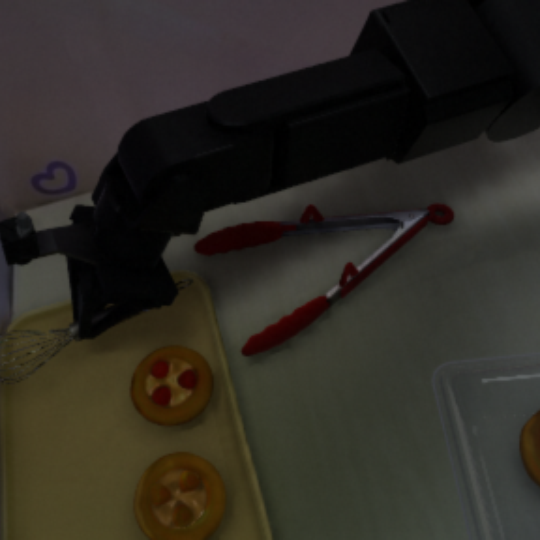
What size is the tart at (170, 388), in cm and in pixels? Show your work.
True size ≈ 7.2 cm
Edges: (158, 425), (184, 347)
Apparent size = √((184 − 158)² + (425 − 347)²) = 82 px
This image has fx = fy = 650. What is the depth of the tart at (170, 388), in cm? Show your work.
Distance from the camera = focal length × true size ÷ apparent size = 650 × 7.2 ÷ 82 = 57.1 cm
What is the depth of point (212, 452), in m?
0.542
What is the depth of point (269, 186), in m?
0.514
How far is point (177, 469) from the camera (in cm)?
51.7
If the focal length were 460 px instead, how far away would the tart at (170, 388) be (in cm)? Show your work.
Distance from the camera = focal length × true size ÷ apparent size = 460 × 7.2 ÷ 82 = 40.4 cm
